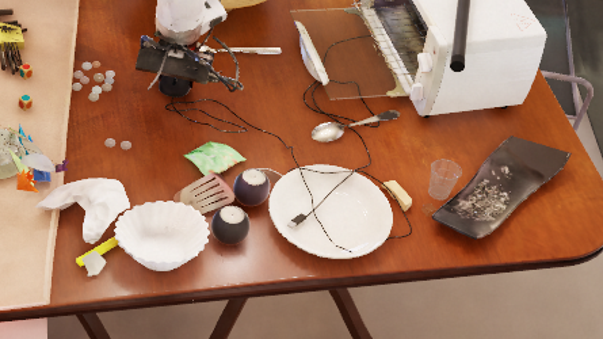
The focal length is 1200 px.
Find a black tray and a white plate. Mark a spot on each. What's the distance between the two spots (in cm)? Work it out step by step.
Black tray: at (531, 159), depth: about 227.3 cm
White plate: at (362, 213), depth: about 216.0 cm
Difference across the image: about 34.8 cm
Depth difference = 227.3 - 216.0 = 11.3 cm
Distance = sqrt(difference across the image^2 + depth difference^2) = sqrt(34.8^2 + 11.3^2) = 36.6 cm
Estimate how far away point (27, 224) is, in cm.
207.1
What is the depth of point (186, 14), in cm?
210.6
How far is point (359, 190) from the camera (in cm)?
218.7
